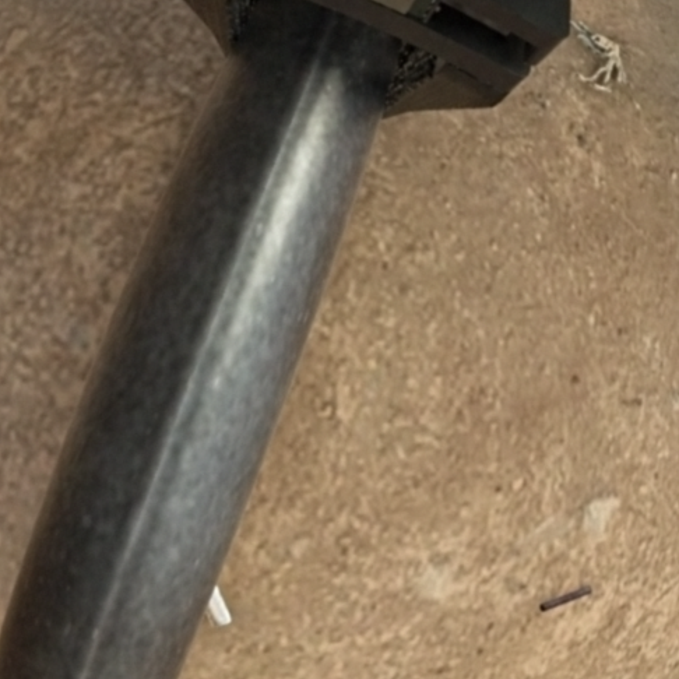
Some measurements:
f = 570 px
Euclidean point (38, 519)–the grey metal pipe seen at (284, 155)	12 cm
depth to the grey metal pipe seen at (284, 155)	15 cm
point (38, 519) camera range	13 cm
